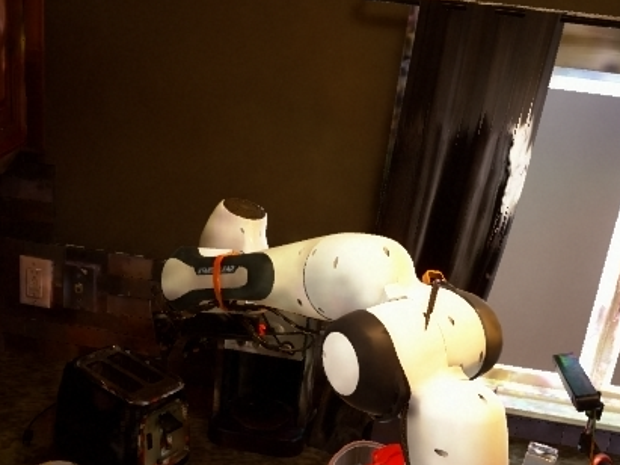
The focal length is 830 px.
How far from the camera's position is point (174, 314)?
112.3 centimetres

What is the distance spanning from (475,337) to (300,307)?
0.229 m

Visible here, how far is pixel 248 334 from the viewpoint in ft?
4.402

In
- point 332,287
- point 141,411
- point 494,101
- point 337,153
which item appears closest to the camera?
point 332,287

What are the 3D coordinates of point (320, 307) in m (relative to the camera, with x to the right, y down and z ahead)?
(0.013, 0.091, 1.015)

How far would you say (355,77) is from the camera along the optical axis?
1.649m

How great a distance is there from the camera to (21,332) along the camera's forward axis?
1.914 meters

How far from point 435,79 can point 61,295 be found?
95.0cm

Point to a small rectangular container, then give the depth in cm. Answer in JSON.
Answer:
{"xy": [539, 464], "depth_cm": 164.1}

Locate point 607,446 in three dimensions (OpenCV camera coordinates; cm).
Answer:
(64.9, 46.7, 184.1)

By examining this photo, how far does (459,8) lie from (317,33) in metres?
0.274

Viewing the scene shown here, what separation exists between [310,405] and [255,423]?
0.484 feet

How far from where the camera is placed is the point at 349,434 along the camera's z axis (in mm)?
1720

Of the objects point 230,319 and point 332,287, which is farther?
point 230,319

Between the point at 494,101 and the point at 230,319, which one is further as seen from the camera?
the point at 494,101

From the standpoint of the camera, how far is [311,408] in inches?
70.58

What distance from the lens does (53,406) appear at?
174.2cm

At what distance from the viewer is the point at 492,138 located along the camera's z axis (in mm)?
1600
